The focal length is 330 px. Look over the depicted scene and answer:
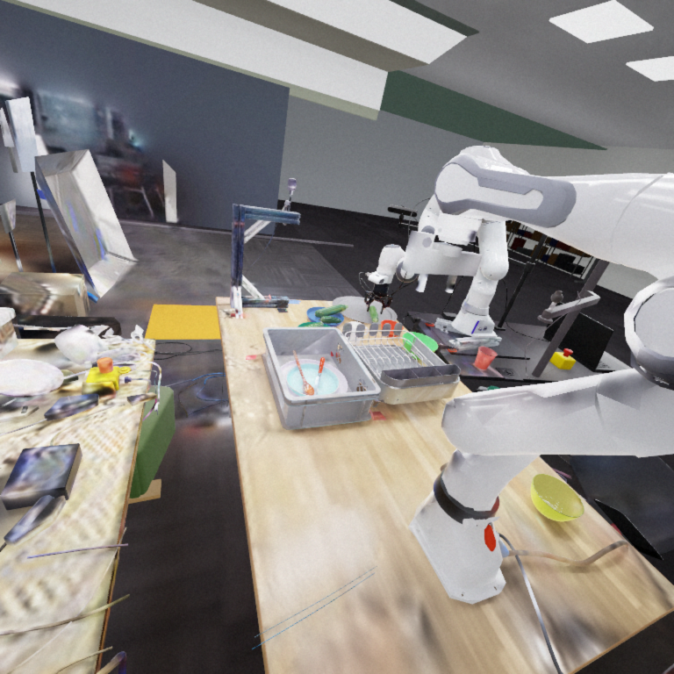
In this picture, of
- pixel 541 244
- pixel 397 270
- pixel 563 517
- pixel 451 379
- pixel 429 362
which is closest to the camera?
pixel 563 517

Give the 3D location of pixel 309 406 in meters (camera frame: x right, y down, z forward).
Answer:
(-0.077, 0.195, 0.915)

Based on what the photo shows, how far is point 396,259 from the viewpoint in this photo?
5.050 feet

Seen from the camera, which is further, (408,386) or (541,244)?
(541,244)

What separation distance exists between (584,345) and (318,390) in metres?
1.47

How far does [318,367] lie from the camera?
119.5cm

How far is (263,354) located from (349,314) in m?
0.62

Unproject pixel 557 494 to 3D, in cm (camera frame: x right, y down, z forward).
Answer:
(60.0, 42.8, 88.8)

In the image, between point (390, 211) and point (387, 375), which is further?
point (390, 211)

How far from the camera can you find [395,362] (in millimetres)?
1319

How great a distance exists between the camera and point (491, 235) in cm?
139.1

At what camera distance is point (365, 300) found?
166.3 cm

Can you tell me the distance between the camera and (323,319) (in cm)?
152.7

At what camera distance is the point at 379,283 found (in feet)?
5.09

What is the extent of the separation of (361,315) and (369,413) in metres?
0.76

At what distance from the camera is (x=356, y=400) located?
949 mm

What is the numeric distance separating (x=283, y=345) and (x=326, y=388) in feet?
0.80
